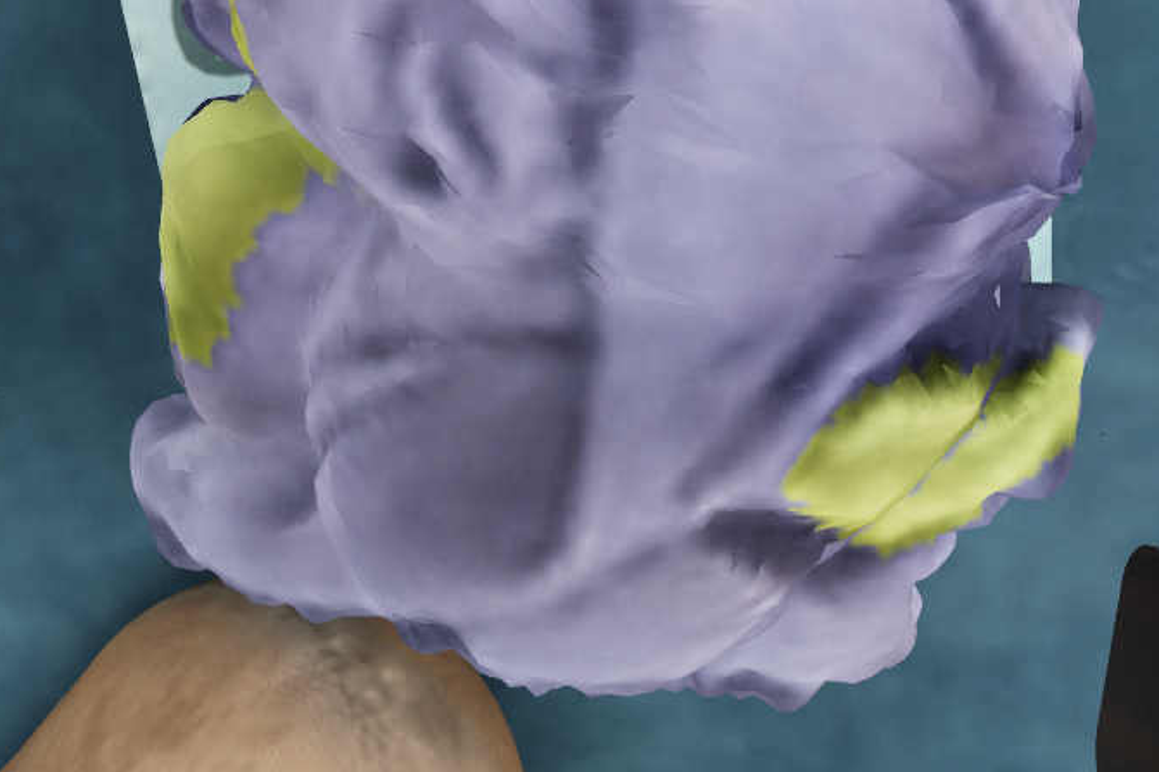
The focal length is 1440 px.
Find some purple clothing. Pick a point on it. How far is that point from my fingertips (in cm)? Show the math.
Where the fingertips would meet: pixel (506, 612), depth ~ 10.8 cm
Purple clothing: pixel (745, 145), depth ~ 15.8 cm
Forward = object depth - fingertip depth = 15.8 - 10.8 = 5.0 cm
Right of the fingertips ~ 2.6 cm
Down from the fingertips ~ -4.1 cm
Distance = sqrt(forward**2 + right**2 + down**2) = sqrt(5.0**2 + 2.6**2 + (-4.1)**2) = 7.0 cm
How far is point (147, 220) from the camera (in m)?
0.364
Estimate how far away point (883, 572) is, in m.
0.239
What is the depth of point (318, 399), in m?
0.197
